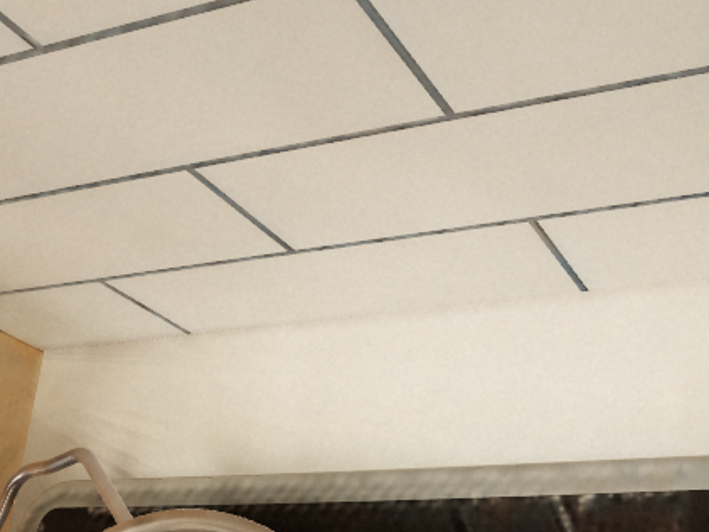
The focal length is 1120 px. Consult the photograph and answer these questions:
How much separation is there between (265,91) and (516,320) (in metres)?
0.09

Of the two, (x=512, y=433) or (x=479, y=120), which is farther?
(x=512, y=433)

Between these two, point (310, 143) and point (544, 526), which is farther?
point (544, 526)

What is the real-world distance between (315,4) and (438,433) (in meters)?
0.11

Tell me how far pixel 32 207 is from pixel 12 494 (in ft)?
0.22

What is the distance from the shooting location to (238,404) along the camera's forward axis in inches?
10.26

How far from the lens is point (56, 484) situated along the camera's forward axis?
27.2 cm

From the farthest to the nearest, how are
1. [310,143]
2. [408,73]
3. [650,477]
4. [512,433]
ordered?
1. [512,433]
2. [650,477]
3. [310,143]
4. [408,73]

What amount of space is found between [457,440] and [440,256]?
0.04m

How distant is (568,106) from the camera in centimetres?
16.8

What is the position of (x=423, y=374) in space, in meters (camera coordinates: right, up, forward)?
(0.015, -0.023, 0.242)

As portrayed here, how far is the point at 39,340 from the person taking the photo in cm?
28.9

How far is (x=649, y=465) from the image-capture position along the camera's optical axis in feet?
0.68

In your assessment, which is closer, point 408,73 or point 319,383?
point 408,73

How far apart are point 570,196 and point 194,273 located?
0.09 m

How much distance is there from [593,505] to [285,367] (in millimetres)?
81

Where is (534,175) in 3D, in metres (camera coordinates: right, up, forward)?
(0.030, 0.015, 0.188)

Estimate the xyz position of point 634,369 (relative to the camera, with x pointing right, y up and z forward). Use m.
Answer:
(0.055, -0.020, 0.221)

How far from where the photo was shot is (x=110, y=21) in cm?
15.7

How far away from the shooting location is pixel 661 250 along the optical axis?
21.1cm

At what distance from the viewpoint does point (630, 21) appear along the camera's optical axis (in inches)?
5.82

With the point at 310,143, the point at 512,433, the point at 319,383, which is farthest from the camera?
the point at 319,383

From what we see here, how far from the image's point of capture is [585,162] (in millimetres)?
183
